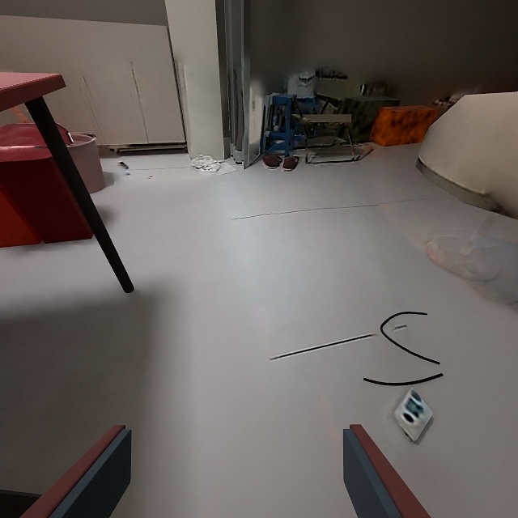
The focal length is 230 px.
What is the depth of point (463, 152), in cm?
80.8
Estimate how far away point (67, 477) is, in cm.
6.6
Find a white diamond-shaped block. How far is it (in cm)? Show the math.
Location: (415, 413)
Endpoints: (399, 425), (425, 404)
Size in pixels = √((425 − 399)² + (425 − 404)²) = 33 px
Physical size ≈ 9.9 cm
Depth = focal length × physical size ÷ size in pixels = 230 × 9.9 ÷ 33 = 69.0 cm
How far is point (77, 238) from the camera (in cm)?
120.8
